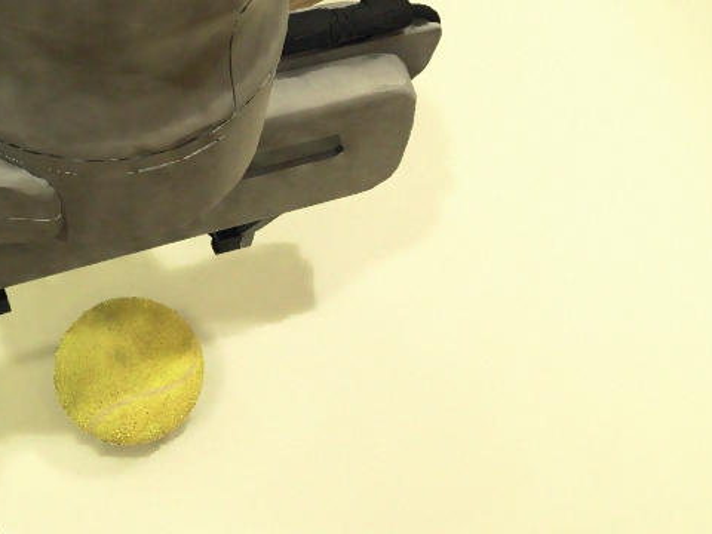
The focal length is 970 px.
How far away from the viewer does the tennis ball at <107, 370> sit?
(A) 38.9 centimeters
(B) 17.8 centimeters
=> A
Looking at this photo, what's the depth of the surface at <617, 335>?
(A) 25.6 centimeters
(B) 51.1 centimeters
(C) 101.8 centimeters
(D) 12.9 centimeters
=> B
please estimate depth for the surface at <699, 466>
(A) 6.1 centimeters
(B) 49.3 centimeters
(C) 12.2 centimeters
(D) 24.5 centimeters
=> B
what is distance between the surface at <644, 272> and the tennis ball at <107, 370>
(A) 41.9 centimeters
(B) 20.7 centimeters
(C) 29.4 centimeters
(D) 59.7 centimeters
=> C
